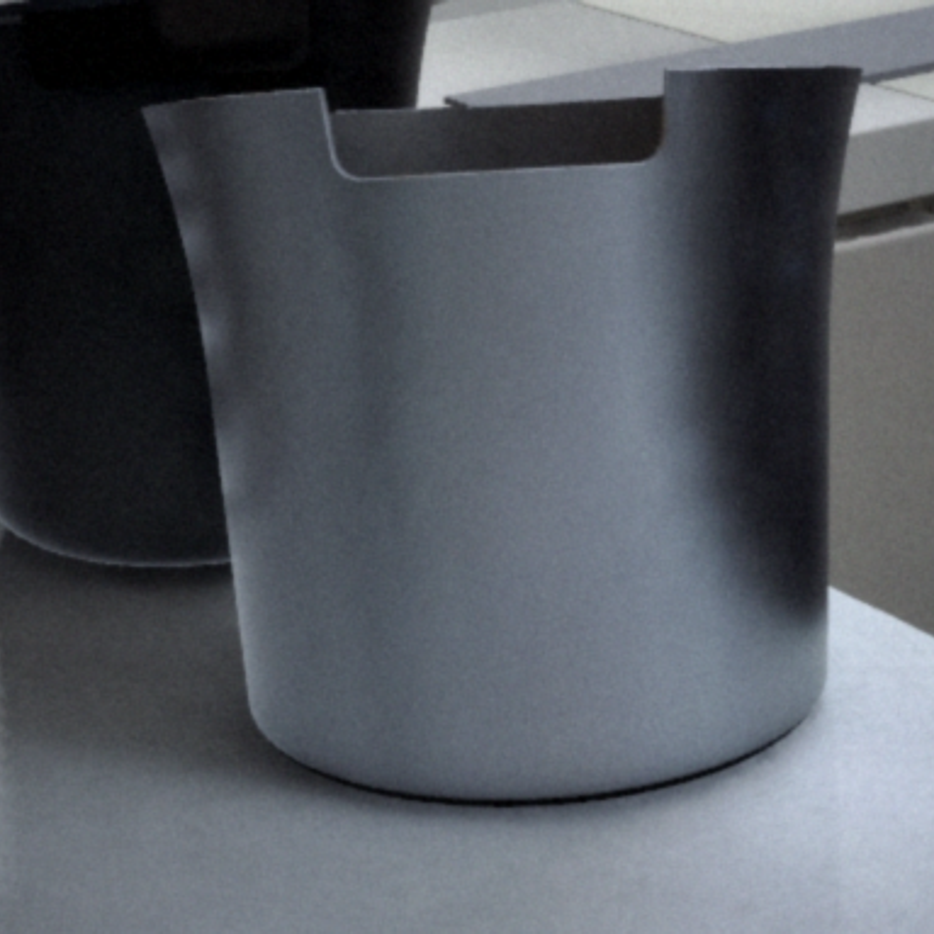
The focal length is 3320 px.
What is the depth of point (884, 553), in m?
2.01
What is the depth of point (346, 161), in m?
0.86
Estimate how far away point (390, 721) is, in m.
0.77
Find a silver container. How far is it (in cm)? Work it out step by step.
Position in the image: (511, 473)
Edge pixels: (219, 458), (828, 425)
Span in the image = √((828 - 219)² + (458 - 425)²) = 610 px
Physical span ≈ 14.4 cm
Distance = focal length × physical span / span in the image = 3320 × 14.4 / 610 = 78.4 cm
